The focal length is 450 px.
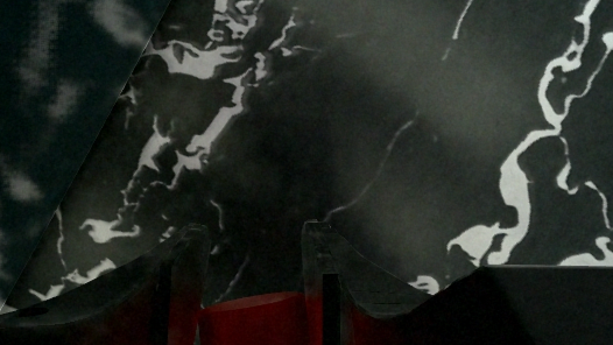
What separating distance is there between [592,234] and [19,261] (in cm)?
23.0

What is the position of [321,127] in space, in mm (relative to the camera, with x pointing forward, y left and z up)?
(185, -6, 19)

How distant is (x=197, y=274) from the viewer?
12.8 cm

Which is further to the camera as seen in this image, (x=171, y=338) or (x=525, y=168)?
(x=525, y=168)

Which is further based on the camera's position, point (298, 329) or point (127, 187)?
point (127, 187)

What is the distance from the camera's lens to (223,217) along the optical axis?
0.612 feet

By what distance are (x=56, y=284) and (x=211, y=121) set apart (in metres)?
0.093

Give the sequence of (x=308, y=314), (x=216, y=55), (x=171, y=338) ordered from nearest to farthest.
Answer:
(x=171, y=338)
(x=308, y=314)
(x=216, y=55)

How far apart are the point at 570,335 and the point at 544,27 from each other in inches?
7.42

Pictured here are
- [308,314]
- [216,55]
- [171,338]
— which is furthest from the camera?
[216,55]

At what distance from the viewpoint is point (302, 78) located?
18.4cm

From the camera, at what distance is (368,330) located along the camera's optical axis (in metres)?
0.063

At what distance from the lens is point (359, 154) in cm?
18.7

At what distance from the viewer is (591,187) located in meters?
0.191

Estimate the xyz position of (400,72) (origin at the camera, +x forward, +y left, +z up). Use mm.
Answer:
(185, -38, 41)

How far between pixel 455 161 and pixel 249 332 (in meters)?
0.114

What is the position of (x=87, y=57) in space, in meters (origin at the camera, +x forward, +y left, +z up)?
(0.135, 0.067, 0.035)

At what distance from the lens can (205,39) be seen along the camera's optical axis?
182 millimetres

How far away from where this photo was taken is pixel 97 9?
0.126m

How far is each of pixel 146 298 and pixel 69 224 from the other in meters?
0.113

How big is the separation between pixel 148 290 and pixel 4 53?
0.202 ft

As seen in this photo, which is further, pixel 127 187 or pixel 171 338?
pixel 127 187

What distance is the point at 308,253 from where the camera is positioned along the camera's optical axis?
12.6cm
